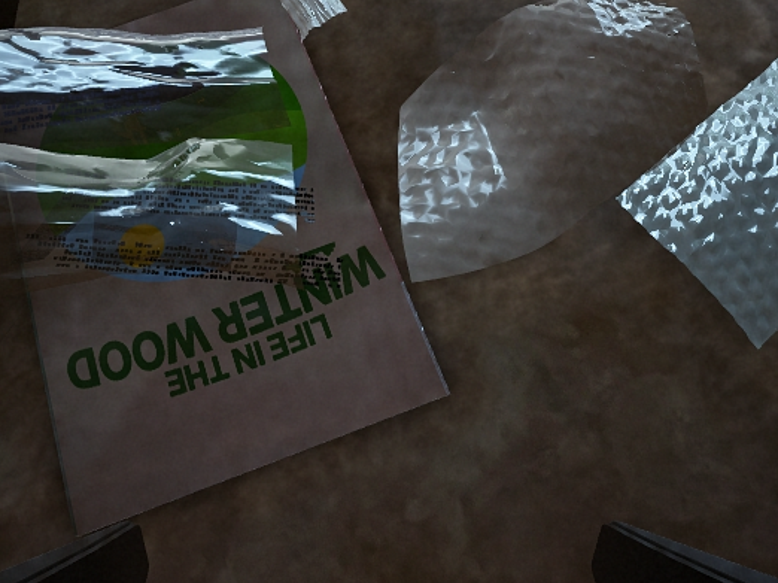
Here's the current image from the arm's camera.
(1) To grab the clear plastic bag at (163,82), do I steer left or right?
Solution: left
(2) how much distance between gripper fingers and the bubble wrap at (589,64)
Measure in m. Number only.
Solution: 0.217
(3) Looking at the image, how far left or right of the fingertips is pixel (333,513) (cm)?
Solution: 1.0 left
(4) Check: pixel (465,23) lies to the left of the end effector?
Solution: nope
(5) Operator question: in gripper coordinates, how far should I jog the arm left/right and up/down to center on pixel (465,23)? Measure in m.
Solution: 0.053 right; 0.020 up
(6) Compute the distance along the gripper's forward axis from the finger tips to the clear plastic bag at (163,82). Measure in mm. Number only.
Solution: 196
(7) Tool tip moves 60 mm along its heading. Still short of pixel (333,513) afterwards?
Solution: yep
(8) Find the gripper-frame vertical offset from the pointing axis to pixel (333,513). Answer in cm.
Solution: 12.2 down
